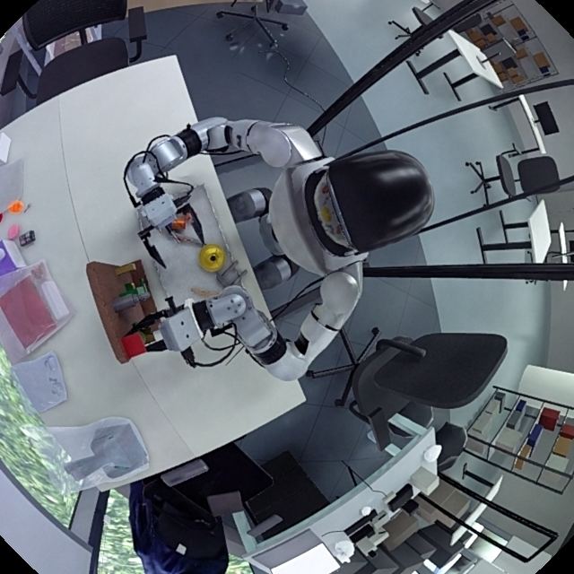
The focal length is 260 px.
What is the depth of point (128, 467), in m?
0.52
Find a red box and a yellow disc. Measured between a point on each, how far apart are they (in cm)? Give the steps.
Red box: pixel (22, 321), depth ≈ 39.5 cm
Yellow disc: pixel (204, 260), depth ≈ 62.1 cm
Offset across the image ≈ 45.8 cm
Depth offset = 62.1 − 39.5 = 22.6 cm
Straight-line distance = √(offset across the image² + depth offset²) = √(45.8² + 22.6²) = 51.1 cm
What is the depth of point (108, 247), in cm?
55.4
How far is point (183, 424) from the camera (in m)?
0.64
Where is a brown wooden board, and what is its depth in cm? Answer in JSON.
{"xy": [107, 282], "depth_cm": 35.9}
